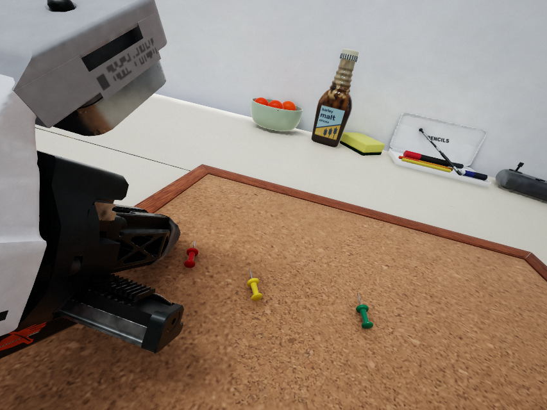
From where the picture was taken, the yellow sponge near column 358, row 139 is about 54 cm away.
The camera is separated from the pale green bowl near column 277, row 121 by 53 cm.
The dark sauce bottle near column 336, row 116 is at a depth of 51 cm.
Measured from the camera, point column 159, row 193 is 23 cm away.
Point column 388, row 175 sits 44 cm from the camera.
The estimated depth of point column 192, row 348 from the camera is 12 cm.
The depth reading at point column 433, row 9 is 46 cm.
